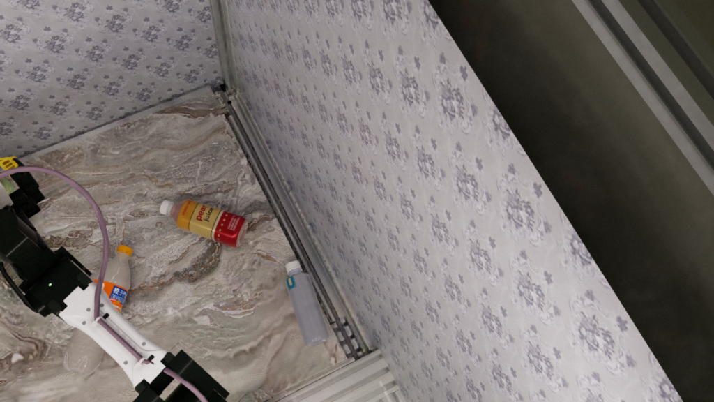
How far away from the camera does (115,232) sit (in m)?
1.413

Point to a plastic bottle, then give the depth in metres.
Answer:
(304, 308), 1.332 metres

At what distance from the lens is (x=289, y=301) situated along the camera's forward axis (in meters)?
1.388

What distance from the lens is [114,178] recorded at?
1.459 metres

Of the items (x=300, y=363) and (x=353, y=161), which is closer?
(x=353, y=161)

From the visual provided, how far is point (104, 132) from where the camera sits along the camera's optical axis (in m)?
1.498

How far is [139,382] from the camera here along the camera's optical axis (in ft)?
2.816

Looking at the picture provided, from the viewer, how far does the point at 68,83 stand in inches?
53.19

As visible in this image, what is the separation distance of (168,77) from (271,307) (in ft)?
1.873

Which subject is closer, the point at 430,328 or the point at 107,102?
the point at 430,328

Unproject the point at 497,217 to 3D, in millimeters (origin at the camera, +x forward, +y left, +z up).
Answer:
(598, -127, -15)

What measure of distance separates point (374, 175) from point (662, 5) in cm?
56.9

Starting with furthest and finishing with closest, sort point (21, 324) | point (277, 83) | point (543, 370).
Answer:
point (21, 324), point (277, 83), point (543, 370)

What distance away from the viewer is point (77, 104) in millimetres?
1421

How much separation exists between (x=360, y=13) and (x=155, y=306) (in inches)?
34.70

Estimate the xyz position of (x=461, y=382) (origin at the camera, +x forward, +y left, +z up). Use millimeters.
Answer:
(911, -145, -249)

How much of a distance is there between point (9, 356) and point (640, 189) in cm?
121.2

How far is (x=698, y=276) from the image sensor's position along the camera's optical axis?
591 mm
